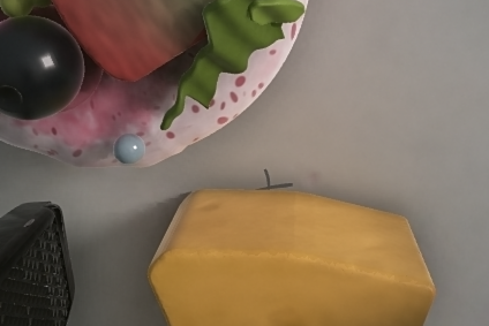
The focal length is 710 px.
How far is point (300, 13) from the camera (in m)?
0.10
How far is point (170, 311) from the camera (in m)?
0.12
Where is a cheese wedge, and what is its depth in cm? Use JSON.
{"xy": [305, 268], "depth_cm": 11.3}
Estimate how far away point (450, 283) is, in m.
0.15
